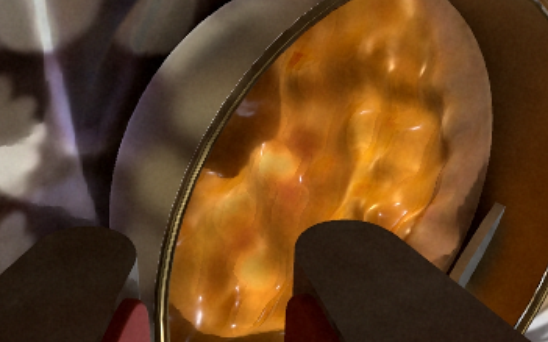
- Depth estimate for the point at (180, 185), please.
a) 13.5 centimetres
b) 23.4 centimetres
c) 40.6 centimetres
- a
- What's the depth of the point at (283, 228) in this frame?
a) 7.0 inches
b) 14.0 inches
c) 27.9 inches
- a
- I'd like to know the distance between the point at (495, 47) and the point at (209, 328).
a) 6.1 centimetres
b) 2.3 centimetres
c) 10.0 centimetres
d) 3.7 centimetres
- c
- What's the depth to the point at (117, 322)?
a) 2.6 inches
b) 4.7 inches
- b
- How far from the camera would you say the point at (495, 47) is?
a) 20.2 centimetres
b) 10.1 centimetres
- a
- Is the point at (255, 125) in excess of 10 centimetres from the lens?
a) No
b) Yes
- b
